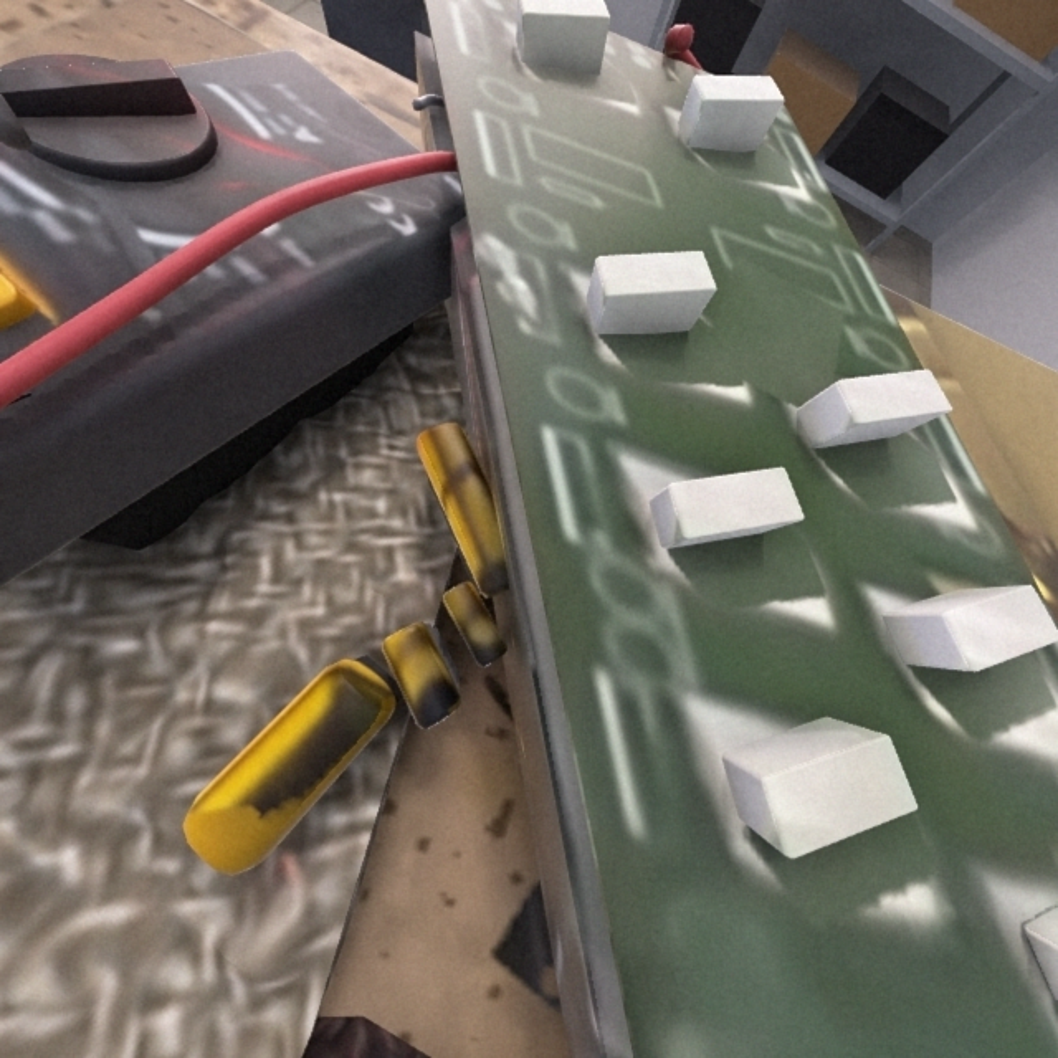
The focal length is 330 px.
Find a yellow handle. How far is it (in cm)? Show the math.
Position in the image: (298, 779)
Opposite edges: (258, 735), (320, 797)
Apparent size = sqrt((320 - 258)**2 + (797 - 735)**2) = 88 px
True size ~ 1.5 cm
Depth = focal length * true size / apparent size = 330 * 1.5 / 88 = 5.6 cm
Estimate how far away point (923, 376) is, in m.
0.065
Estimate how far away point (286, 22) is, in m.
0.157
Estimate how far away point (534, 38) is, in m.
0.082
